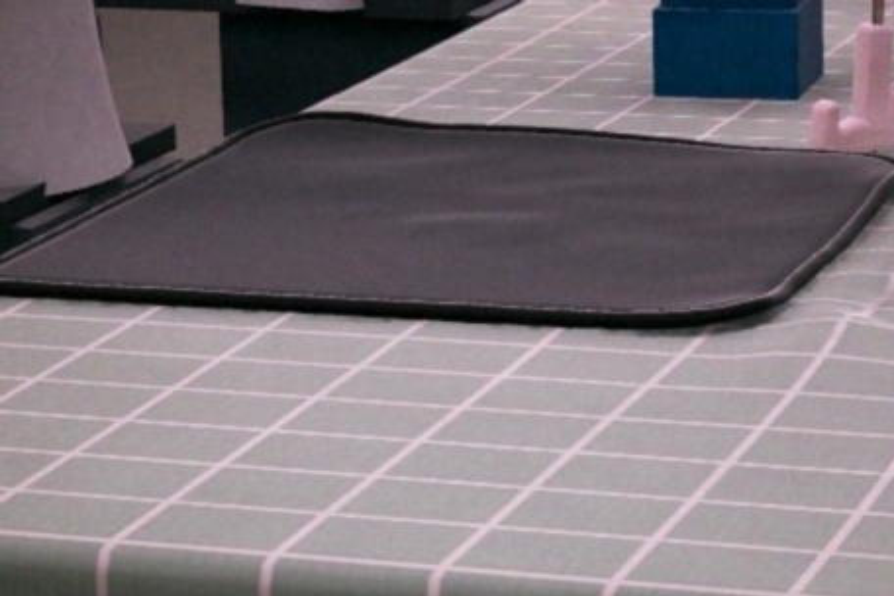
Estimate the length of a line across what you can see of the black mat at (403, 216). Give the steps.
Real span ≈ 28.8 cm
Opposite edges: (108, 200), (852, 242)
Apparent span = √((852 − 108)² + (242 − 200)²) = 745 px
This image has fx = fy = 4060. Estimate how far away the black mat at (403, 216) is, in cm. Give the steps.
Depth = focal length × real span / apparent span = 4060 × 28.8 / 745 = 157.0 cm
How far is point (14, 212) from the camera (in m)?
1.531
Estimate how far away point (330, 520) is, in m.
1.130
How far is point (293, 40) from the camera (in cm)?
201.6
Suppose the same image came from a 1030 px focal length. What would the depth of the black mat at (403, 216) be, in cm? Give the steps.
Depth = focal length × real span / apparent span = 1030 × 28.8 / 745 = 39.8 cm
